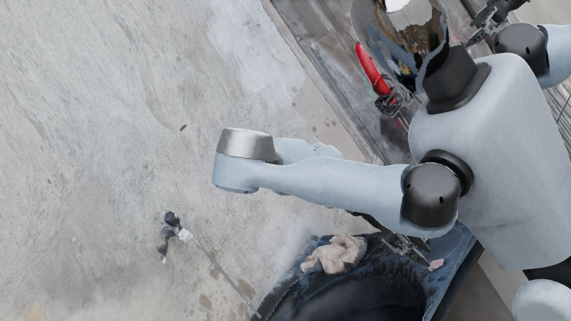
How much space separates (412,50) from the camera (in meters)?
2.721

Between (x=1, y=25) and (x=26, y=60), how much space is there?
0.277 feet

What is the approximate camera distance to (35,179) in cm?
302.1

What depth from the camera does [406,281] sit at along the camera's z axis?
128.62 inches

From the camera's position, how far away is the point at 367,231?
3.676 m

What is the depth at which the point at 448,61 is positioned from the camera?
276.9 cm

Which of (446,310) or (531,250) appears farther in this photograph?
(446,310)

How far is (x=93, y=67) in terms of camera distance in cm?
316.4

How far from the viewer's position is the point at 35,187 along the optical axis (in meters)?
3.017

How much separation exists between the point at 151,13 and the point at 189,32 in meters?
0.109

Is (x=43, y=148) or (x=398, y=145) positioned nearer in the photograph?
(x=43, y=148)

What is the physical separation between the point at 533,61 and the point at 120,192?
0.884m

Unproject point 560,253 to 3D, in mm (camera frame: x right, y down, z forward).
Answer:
(512, 172, 2858)

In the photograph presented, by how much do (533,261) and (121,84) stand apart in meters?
0.938

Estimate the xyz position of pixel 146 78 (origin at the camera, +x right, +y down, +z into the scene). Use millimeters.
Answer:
(-294, -175, 3263)

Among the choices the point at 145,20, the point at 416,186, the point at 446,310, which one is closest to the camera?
the point at 416,186

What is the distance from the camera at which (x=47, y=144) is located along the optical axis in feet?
10.018
